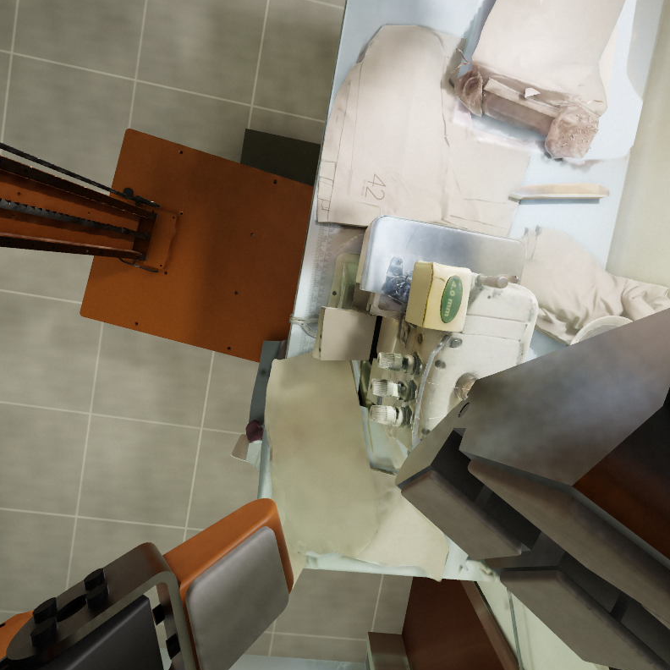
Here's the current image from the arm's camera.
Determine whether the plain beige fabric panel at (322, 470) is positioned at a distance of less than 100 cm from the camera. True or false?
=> True
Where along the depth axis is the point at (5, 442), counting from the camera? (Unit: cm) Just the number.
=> 133
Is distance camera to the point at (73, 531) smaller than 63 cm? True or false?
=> False
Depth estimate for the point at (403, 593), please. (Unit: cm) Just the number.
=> 155
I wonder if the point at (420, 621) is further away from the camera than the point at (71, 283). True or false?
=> True
